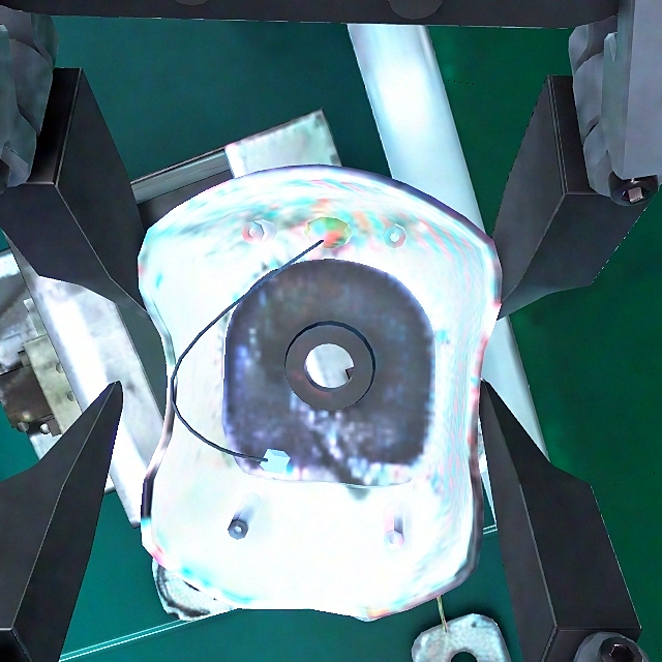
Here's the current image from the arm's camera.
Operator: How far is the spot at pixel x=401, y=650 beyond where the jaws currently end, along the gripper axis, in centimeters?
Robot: 11.4
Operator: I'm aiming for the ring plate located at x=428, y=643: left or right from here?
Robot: right
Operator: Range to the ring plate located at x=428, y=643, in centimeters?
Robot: 45.5
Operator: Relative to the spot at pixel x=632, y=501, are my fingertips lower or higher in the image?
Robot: Higher
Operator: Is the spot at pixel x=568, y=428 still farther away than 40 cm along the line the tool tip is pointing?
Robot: No
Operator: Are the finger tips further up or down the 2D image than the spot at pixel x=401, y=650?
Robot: Up
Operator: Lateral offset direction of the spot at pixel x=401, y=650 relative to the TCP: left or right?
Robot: right
